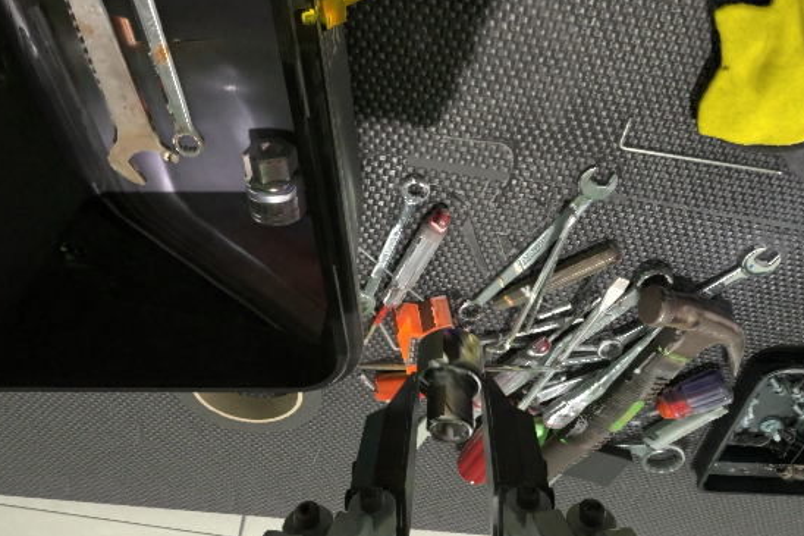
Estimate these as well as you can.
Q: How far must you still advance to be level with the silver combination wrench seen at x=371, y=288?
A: The silver combination wrench seen at x=371, y=288: 17.0 centimetres.
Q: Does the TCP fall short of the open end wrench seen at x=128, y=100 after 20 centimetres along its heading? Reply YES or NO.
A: NO
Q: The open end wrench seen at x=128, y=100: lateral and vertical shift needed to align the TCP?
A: Move the gripper 16.2 centimetres left and 8.2 centimetres up.
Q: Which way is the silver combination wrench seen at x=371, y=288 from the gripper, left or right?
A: That's left.
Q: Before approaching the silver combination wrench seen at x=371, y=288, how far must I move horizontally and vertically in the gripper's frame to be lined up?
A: To line the gripper up with the silver combination wrench seen at x=371, y=288 in its own frame, it should move 5.1 centimetres left and 4.0 centimetres down.
